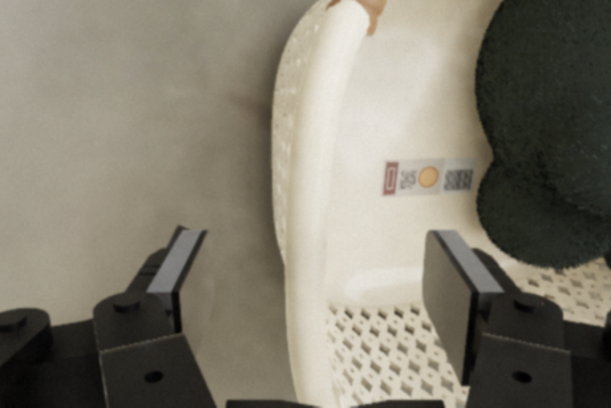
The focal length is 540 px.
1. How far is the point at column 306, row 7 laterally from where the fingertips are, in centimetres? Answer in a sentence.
The lateral move that lines the hand up with the point at column 306, row 7 is 0.2 centimeters to the left.
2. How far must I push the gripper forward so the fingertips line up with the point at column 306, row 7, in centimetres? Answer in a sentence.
Along where the gripper points, the separation between its tips and the point at column 306, row 7 is 13.8 centimeters.
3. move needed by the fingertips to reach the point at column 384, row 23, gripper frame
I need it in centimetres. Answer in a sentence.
From the current fingertip position, the point at column 384, row 23 is reached by moving 3.6 centimeters to the right, 6.1 centimeters up and 14.6 centimeters forward.
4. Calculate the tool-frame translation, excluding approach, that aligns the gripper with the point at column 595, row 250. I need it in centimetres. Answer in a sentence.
To center the point at column 595, row 250 on the tool axis, the gripper moves 13.9 centimeters to the right and 4.5 centimeters down.
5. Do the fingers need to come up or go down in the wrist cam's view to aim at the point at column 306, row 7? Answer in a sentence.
To point right at the point at column 306, row 7, the image-frame shift for the gripper is up.
